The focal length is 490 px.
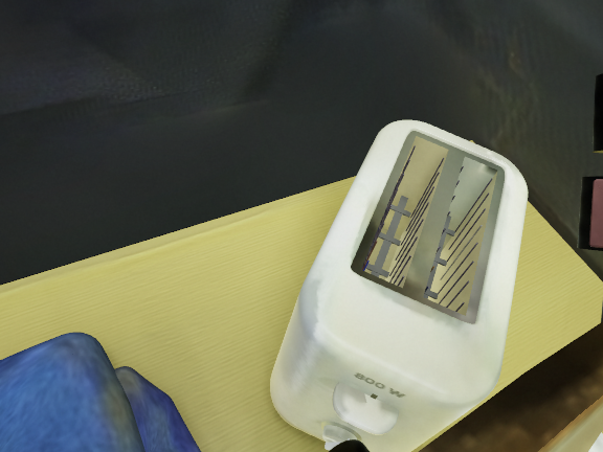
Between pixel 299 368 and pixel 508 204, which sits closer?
pixel 299 368

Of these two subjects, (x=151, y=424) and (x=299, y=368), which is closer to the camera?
(x=299, y=368)

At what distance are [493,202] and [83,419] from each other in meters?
0.32

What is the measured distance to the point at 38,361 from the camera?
0.34m

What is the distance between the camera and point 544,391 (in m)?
0.13

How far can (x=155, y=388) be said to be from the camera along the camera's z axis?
38.0 centimetres

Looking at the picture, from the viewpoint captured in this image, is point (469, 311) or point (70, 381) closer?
point (469, 311)

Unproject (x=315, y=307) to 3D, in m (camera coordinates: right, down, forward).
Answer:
(0.009, 0.047, 0.287)

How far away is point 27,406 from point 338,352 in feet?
0.68

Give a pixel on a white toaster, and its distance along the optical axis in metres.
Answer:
(438, 204), 0.355 metres

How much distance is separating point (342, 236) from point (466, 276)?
0.317ft

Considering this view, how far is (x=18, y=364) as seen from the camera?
33.9cm

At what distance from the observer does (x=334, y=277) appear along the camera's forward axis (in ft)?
0.98

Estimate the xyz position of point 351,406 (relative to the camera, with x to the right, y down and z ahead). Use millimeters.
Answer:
(30, 107, 291)

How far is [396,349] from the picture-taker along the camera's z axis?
10.94 inches

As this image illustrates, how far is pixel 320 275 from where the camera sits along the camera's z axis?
0.30 meters

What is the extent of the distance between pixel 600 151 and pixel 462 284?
7.62 inches

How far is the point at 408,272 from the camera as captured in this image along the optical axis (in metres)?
0.32
